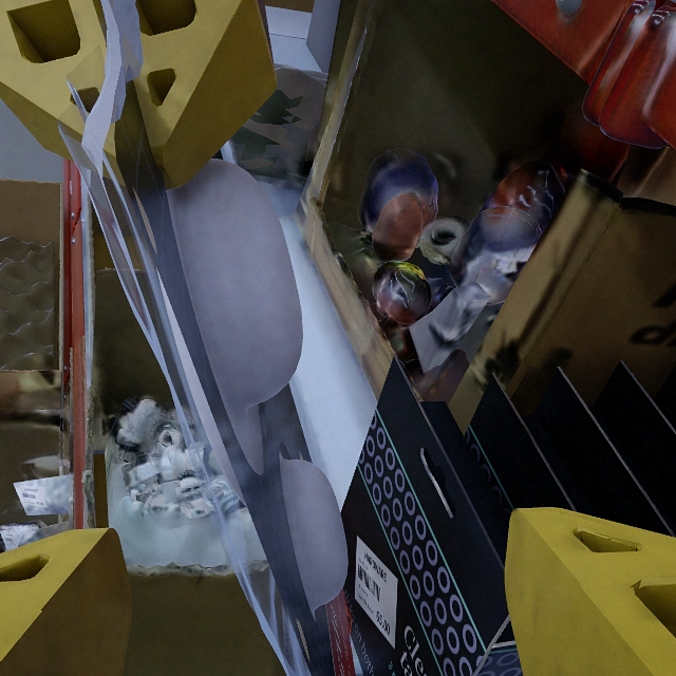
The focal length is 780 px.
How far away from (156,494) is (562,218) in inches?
21.63

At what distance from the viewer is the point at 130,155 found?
4.69 inches

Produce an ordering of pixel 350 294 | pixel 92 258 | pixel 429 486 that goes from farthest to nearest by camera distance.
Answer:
pixel 92 258
pixel 350 294
pixel 429 486

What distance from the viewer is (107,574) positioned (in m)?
0.09

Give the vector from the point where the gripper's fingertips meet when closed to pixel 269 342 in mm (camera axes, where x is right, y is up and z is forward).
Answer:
(-12, 25, 75)

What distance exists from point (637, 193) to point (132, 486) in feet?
1.83

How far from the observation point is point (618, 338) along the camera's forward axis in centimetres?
36.7

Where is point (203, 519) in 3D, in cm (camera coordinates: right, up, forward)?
(-13.1, -17.6, 75.7)

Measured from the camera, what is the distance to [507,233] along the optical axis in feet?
1.83

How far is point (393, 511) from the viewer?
1.102ft

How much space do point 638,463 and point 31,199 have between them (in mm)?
1639

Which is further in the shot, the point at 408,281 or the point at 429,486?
the point at 408,281

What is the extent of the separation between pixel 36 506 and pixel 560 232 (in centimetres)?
87.4

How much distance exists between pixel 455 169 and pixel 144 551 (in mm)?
447

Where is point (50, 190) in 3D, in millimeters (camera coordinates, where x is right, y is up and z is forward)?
(-637, 326, 1727)

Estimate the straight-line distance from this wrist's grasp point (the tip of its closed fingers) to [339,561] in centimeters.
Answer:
14.0

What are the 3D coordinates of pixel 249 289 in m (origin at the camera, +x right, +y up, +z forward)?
(-0.018, 0.010, 0.163)

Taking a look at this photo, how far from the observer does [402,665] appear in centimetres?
33.2

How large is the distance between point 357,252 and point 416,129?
0.364 ft

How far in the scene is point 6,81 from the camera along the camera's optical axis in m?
0.14

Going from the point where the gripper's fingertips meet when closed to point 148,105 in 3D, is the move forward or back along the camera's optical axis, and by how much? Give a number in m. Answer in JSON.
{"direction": "forward", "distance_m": 0.046}

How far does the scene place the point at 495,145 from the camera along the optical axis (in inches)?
26.14

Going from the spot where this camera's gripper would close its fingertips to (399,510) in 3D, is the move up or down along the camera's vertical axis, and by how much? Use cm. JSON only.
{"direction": "down", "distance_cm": 4.7}

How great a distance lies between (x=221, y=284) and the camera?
0.16m

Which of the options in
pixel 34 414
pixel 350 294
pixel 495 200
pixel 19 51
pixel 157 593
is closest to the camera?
pixel 19 51

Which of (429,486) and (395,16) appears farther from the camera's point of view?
(395,16)

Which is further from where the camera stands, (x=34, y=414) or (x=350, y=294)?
(x=34, y=414)
